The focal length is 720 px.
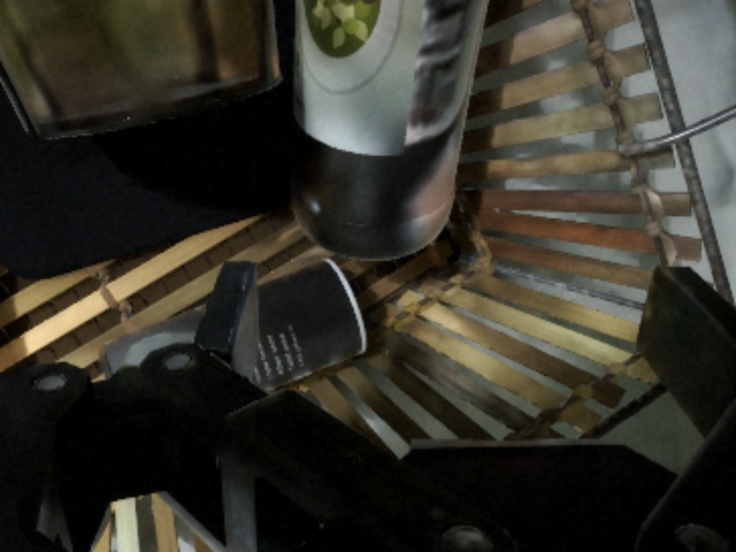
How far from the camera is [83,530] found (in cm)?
10.8

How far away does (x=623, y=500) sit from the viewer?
91 millimetres

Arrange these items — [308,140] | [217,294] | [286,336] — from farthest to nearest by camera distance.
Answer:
[286,336]
[308,140]
[217,294]

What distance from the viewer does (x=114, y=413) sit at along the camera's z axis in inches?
4.26

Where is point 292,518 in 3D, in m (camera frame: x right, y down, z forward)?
(-0.011, 0.035, 0.102)

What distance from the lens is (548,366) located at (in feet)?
0.91

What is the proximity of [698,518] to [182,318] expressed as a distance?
8.27 inches

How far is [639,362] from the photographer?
26.8cm

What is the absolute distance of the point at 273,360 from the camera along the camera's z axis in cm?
26.0

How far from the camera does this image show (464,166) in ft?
0.98

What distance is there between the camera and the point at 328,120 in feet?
0.73

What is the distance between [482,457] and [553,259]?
211 millimetres

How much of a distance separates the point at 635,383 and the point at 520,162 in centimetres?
17.1

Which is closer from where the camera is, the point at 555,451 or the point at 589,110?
the point at 555,451

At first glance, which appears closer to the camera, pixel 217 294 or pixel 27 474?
pixel 27 474

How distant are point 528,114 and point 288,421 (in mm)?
270

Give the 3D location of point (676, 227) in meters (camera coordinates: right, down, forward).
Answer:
(0.157, -0.024, 0.376)
